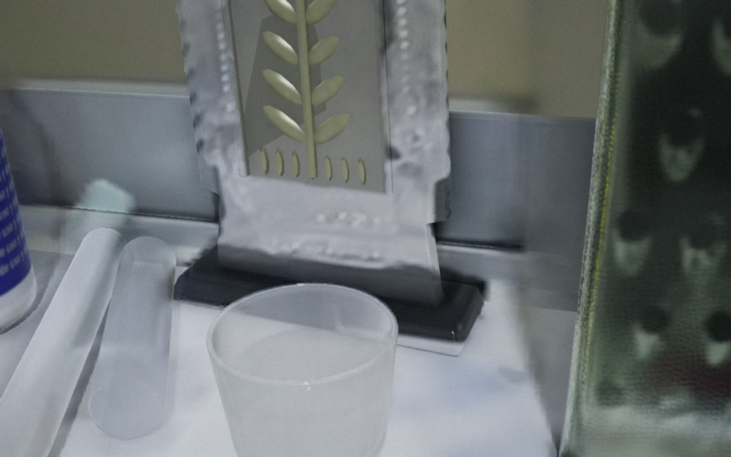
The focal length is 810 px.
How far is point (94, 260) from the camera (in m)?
0.239
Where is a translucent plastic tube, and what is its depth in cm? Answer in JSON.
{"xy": [145, 295], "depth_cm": 21.6}
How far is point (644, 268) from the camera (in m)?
0.149
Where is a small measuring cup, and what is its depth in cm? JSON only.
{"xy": [293, 368], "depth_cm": 19.9}
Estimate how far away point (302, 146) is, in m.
0.222
